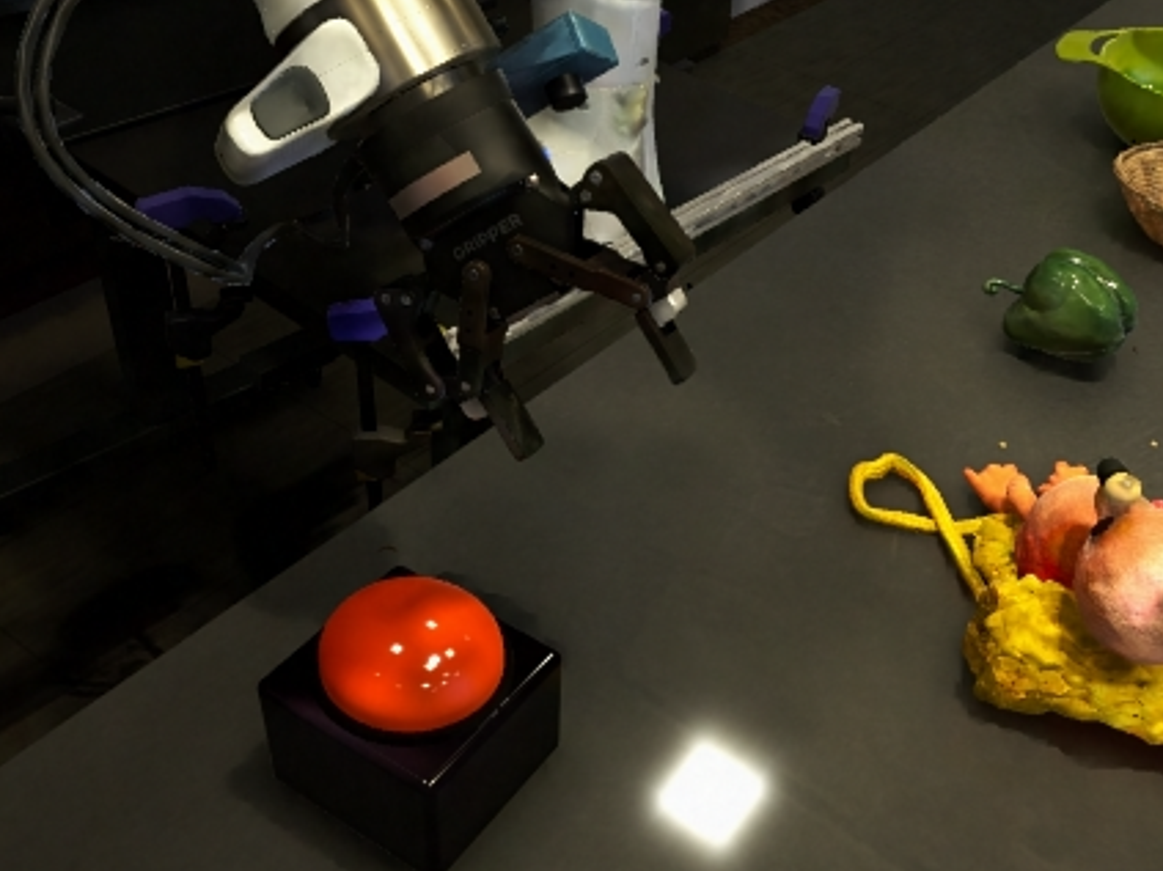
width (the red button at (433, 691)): 0.127 m
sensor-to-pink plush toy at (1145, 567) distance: 0.666 m
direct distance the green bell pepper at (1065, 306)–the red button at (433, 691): 0.572 m
